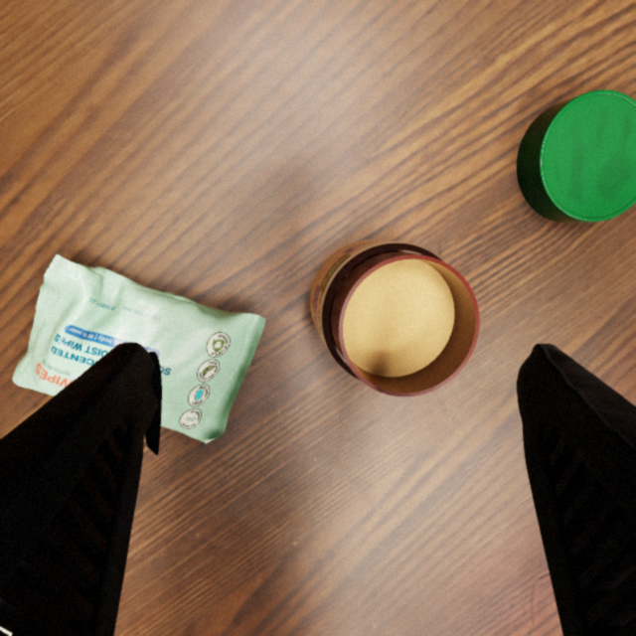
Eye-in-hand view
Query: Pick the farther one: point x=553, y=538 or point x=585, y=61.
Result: point x=585, y=61
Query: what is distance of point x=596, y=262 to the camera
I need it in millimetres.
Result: 290
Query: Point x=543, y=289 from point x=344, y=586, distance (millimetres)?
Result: 224
